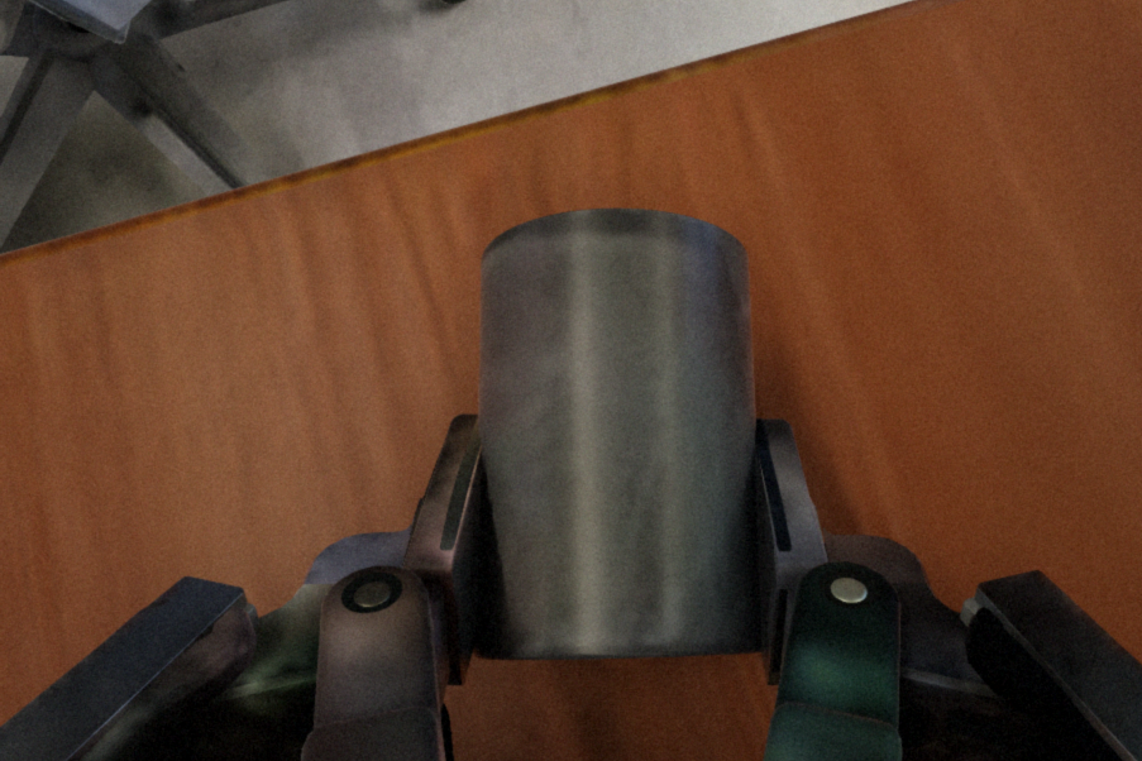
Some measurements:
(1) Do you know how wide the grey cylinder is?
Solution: about 4.0 cm
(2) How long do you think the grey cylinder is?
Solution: about 6.1 cm
